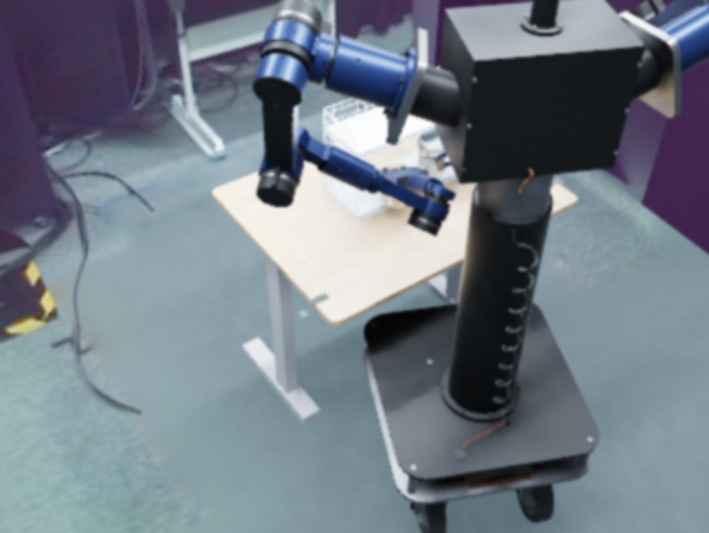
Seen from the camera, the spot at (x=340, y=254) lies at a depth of 2.08 metres.
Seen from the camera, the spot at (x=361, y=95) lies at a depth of 1.44 metres.
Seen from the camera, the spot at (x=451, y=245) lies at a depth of 2.11 metres.
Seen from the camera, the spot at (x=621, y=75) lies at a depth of 1.41 metres.
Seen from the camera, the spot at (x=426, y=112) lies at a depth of 1.46 metres.
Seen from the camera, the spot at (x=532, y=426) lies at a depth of 1.99 metres.
